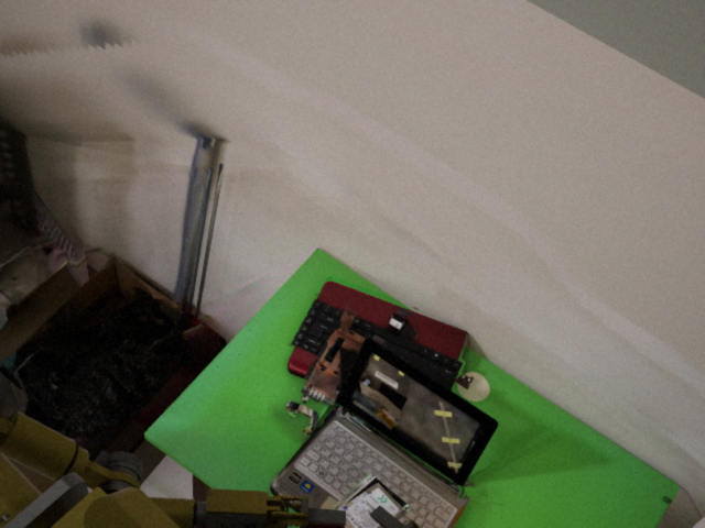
Who is nearer to the camera, the long thin strip at pixel 207,196 or the silver hard drive at pixel 356,512?
The silver hard drive.

How much more depth does the red laptop casing at pixel 379,315 have than the point at 30,494? [feet]
2.8 feet.

Which is closest to the camera between the point at 111,275 and the point at 263,510?
The point at 263,510.

Between the long thin strip at pixel 207,196 and the red laptop casing at pixel 379,315, what's the distance? [feet]
1.4 feet.

closer to camera: the point at 66,386 or the point at 350,462?
The point at 350,462.

How far into the scene is the point at 164,402, counting from the camera? [feet]
8.8 feet.

